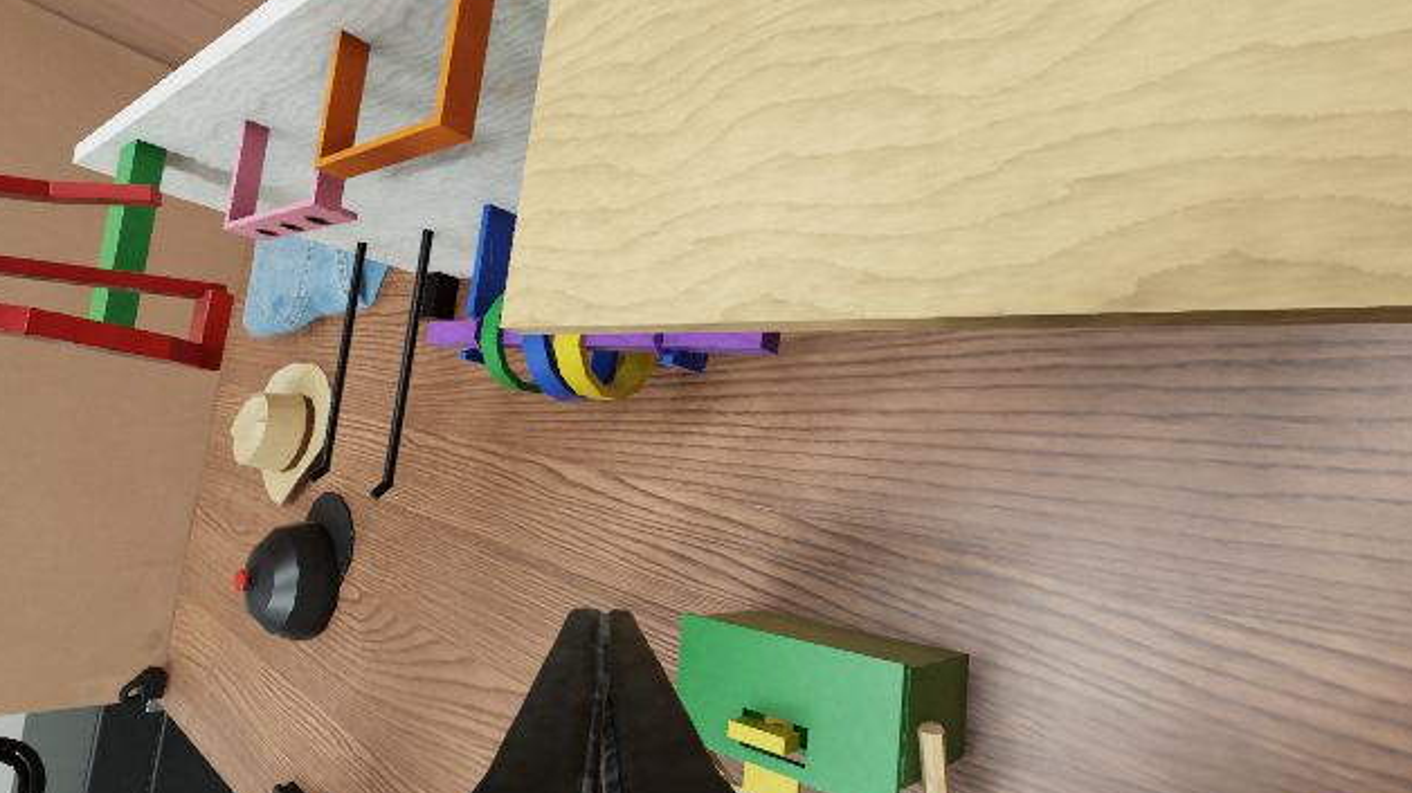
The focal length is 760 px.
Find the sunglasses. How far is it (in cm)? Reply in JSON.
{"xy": [205, 322], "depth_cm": 19.9}
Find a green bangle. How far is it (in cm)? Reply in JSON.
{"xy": [489, 340], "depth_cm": 42.6}
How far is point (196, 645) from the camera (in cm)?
95.4
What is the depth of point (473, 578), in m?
0.60
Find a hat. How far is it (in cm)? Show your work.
Pixel: (273, 587)
Endpoints: (249, 615), (355, 540)
Span in the image = √((355 − 249)² + (615 − 540)²) = 130 px
Physical span ≈ 12.5 cm
Depth = focal length × physical span / span in the image = 760 × 12.5 / 130 = 73.1 cm
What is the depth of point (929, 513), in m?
0.37
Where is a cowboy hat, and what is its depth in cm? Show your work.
Pixel: (277, 418)
Endpoints: (254, 467), (323, 370)
Span in the image = √((323 − 254)² + (467 − 370)²) = 119 px
Physical span ≈ 12.6 cm
Depth = focal length × physical span / span in the image = 760 × 12.6 / 119 = 80.5 cm
